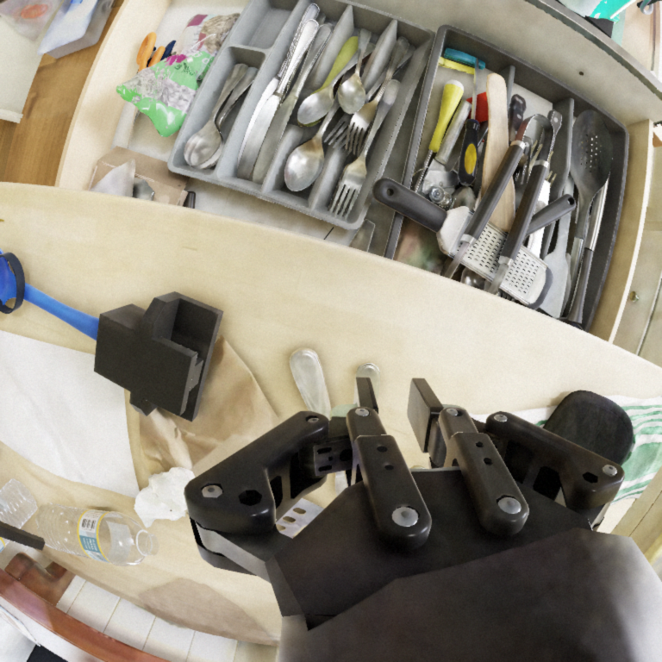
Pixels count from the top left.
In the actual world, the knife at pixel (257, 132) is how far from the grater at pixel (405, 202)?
Around 0.205 metres
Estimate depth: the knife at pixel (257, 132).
Around 0.364 metres
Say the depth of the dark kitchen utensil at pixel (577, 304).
Around 0.385 metres
